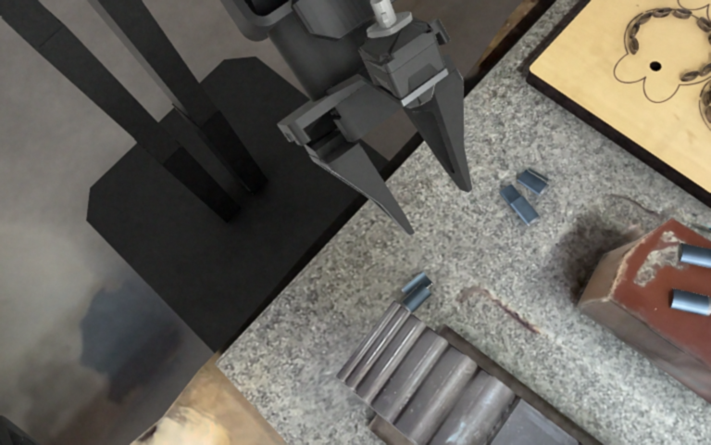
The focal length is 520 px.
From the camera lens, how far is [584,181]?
1.467 feet

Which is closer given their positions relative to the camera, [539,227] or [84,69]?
[539,227]

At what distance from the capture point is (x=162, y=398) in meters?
1.395

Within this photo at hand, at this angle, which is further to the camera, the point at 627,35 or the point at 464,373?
the point at 627,35

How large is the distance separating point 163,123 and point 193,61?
0.426m

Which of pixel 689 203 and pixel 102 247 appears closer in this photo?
pixel 689 203

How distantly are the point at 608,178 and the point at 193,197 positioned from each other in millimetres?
1053

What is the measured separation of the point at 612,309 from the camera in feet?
1.193

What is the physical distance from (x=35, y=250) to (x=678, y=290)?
1.678m

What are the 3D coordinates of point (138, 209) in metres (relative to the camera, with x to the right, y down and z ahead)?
(-0.539, -0.033, 1.303)

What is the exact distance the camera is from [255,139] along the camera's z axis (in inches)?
52.31

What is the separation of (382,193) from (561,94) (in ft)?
0.793

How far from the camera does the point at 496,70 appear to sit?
48.6cm

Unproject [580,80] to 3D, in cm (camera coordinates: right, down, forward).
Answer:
(19.5, -12.3, 45.5)

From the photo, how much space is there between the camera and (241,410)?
1.471 ft

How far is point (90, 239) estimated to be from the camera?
5.088ft

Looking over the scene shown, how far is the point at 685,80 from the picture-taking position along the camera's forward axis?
1.455 ft
